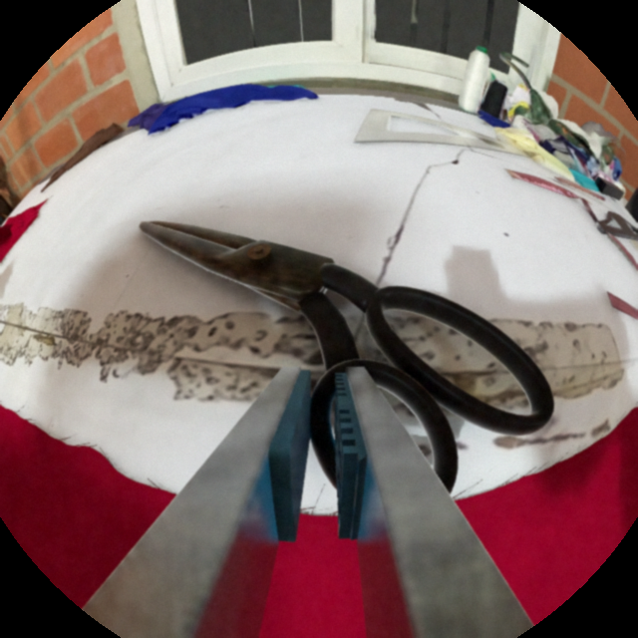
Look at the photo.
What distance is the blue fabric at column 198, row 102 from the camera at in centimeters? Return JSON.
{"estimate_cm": 33.9}
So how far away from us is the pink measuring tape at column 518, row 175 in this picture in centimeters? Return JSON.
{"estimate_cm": 20.2}
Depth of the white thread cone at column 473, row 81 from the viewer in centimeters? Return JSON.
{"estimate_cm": 30.3}
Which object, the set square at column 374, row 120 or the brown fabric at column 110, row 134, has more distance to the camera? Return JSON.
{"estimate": "brown fabric"}
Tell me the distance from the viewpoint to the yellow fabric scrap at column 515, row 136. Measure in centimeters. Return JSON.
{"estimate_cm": 27.3}
